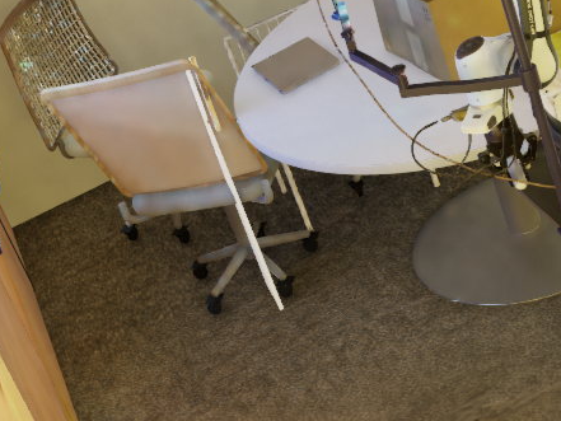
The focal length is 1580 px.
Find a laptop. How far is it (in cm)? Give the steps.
Pixel: (274, 70)
Edge pixels: (266, 81), (326, 49)
Size in the image = sqrt((326 - 266)^2 + (81 - 49)^2) = 68 px
True size: about 20.2 cm
Depth = focal length * true size / size in the image = 1580 * 20.2 / 68 = 469.4 cm
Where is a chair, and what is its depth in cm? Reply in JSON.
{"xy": [141, 158], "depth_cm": 467.1}
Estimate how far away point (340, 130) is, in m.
4.20
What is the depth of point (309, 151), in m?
4.15
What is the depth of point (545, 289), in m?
4.51
